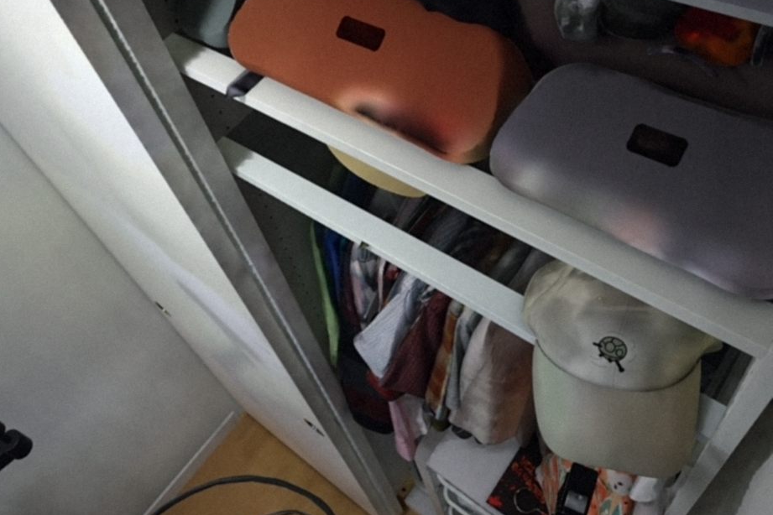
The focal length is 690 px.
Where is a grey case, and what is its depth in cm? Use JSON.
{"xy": [640, 143], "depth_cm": 60.4}
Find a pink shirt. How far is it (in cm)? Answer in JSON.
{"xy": [403, 433], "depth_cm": 150.5}
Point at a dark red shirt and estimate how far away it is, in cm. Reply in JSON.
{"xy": [430, 326], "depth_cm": 108.1}
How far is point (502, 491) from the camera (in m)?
1.551
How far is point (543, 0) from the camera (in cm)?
59.6
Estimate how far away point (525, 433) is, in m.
1.518
